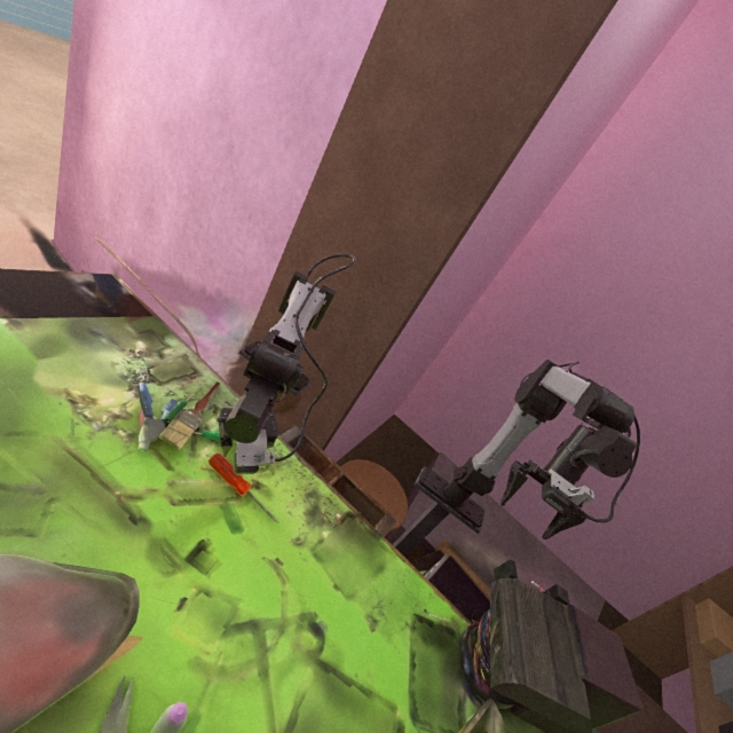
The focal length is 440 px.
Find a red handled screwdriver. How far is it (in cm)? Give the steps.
Pixel: (237, 482)
Endpoints: (211, 456), (278, 523)
Apparent span = sqrt((278 - 211)**2 + (523 - 456)**2) = 95 px
Physical span ~ 19.8 cm
Distance from the camera = focal length * physical span / apparent span = 440 * 19.8 / 95 = 91.7 cm
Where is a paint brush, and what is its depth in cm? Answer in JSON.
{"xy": [179, 439], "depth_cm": 92.1}
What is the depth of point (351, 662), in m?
0.79
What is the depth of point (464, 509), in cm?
119.5
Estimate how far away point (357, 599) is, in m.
0.88
